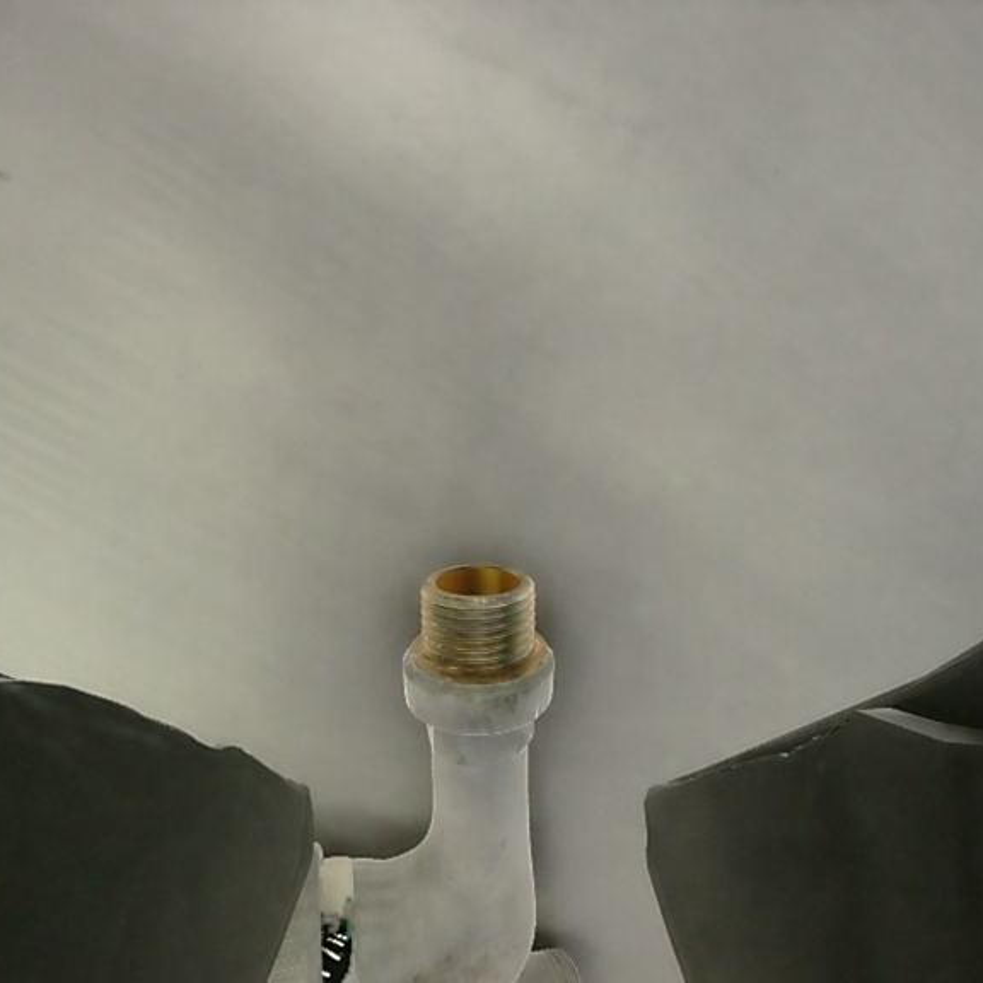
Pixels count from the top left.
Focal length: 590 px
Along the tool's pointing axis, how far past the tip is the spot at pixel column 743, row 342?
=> 46 mm
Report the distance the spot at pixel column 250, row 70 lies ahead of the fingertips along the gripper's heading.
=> 37 mm
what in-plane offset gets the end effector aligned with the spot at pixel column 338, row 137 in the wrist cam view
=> 25 mm to the left / 96 mm up
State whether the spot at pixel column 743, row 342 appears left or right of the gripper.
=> Right
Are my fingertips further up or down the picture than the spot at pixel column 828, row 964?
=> Up
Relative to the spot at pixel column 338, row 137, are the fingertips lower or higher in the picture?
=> Lower
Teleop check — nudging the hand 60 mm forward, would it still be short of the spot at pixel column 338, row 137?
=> No
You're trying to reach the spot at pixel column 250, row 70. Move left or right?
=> Left
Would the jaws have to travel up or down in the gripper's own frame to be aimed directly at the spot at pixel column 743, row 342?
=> Up
